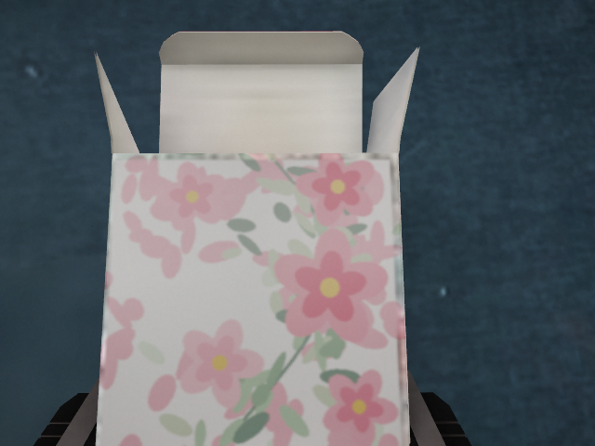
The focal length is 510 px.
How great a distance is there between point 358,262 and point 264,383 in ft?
0.095

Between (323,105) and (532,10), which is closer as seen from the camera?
(323,105)

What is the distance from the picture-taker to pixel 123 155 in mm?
101

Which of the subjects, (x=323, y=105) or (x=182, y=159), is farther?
(x=323, y=105)

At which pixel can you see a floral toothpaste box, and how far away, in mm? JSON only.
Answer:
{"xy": [274, 296], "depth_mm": 97}

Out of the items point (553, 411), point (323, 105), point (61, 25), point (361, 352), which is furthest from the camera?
point (61, 25)

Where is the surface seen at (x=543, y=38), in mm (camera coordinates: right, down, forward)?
(128, -96, 269)

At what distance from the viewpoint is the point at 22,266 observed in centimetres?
23.8

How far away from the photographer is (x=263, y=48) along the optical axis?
0.462ft

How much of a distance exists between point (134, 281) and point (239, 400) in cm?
3.0

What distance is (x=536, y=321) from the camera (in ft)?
0.790

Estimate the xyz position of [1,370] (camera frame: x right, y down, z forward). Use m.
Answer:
(-0.137, 0.068, 0.229)

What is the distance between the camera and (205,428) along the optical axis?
9.3 centimetres

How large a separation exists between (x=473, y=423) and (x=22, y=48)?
0.289 m

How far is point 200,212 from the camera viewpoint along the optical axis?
3.92 inches

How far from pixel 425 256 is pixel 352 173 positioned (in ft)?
0.504

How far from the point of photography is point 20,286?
9.31 inches

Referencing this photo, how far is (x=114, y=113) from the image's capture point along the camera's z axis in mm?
114
